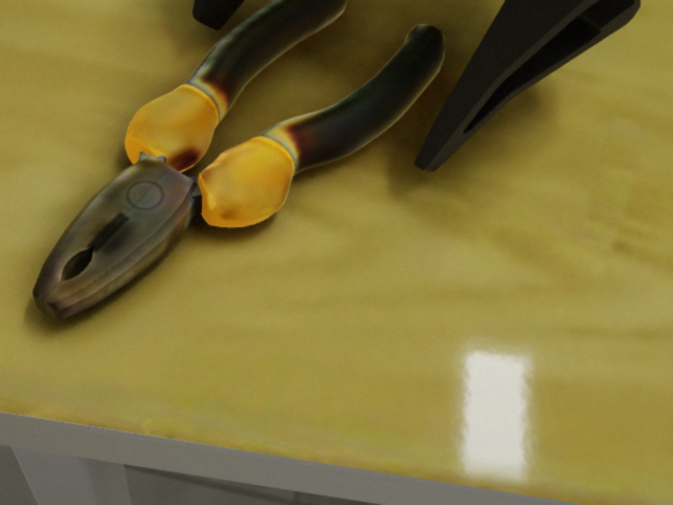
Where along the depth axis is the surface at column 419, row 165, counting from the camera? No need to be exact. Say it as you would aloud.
Twenty-four centimetres.
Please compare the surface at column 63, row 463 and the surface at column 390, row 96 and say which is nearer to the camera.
The surface at column 390, row 96.
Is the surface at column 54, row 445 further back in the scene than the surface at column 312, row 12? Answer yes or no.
No.
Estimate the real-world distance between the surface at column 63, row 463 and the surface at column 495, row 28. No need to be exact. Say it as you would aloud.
Twenty-seven centimetres.
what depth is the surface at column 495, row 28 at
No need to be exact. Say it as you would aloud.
Twenty-two centimetres.
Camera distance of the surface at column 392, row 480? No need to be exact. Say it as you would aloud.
Twenty-one centimetres.
